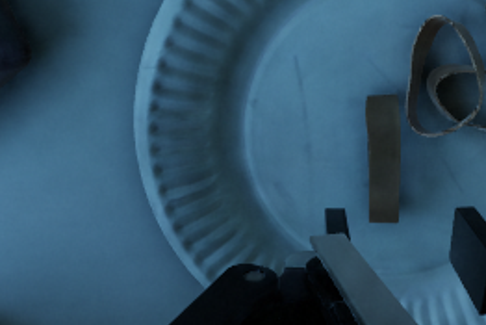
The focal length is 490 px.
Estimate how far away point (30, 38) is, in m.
0.208
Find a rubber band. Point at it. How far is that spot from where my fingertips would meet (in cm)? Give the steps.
Where the fingertips would meet: at (398, 232), depth ≈ 16.6 cm
Rubber band: at (384, 168), depth ≈ 19.8 cm
Ahead = object depth - fingertip depth = 19.8 - 16.6 = 3.2 cm
Right of the fingertips ≈ -0.1 cm
Down from the fingertips ≈ -1.8 cm
Straight-line distance = √(ahead² + right² + down²) = √(3.2² + (-0.1)² + (-1.8)²) = 3.7 cm
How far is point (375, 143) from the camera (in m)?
0.196
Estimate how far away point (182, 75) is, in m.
0.195
